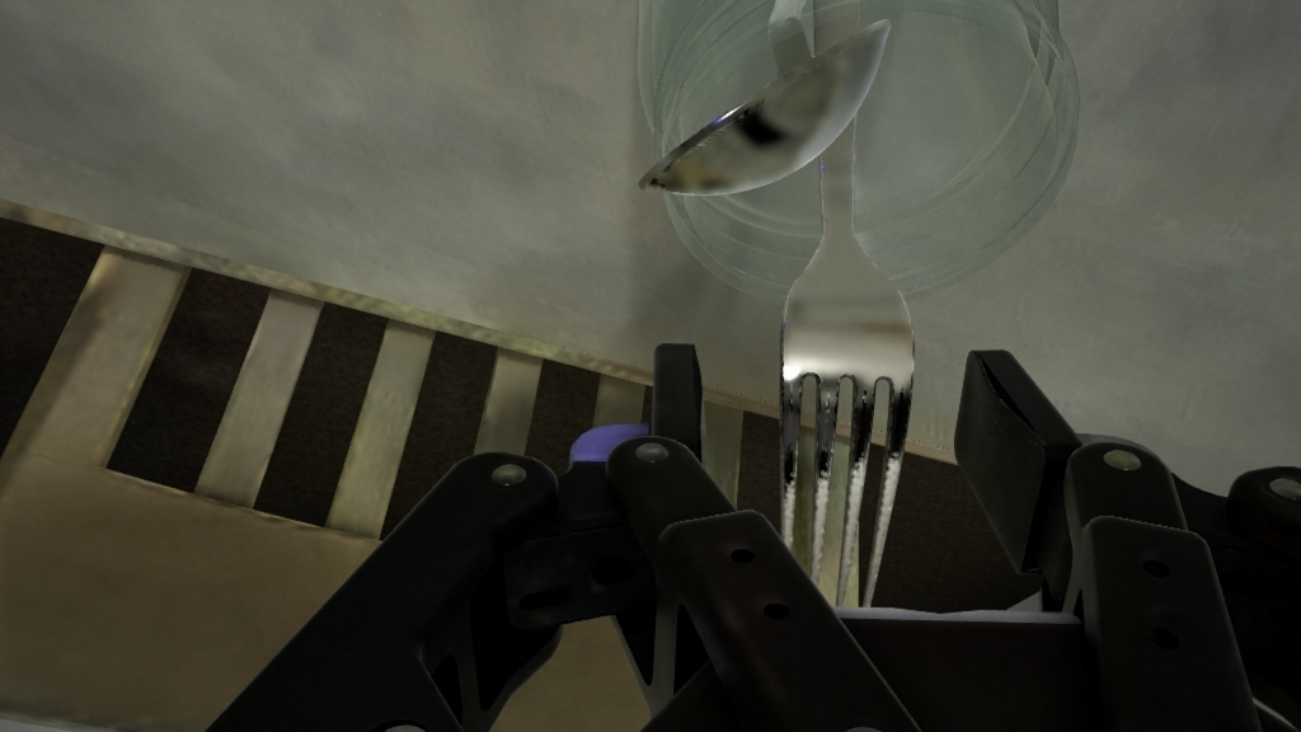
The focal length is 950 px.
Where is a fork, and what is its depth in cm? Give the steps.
Location: (836, 327)
Opposite edges: (780, 358), (914, 360)
Size in the image = sqrt((914 - 780)^2 + (360 - 358)^2) = 134 px
Physical size ≈ 2.5 cm
Distance from the camera = focal length * physical size / size in the image = 950 * 2.5 / 134 = 17.7 cm
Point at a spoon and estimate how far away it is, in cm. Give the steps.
Location: (813, 101)
Opposite edges: (701, 195), (870, 25)
Size in the image = sqrt((870 - 701)^2 + (195 - 25)^2) = 240 px
Physical size ≈ 3.0 cm
Distance from the camera = focal length * physical size / size in the image = 950 * 3.0 / 240 = 11.9 cm
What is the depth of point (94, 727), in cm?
37.5
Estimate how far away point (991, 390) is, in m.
0.151
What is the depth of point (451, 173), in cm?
33.0
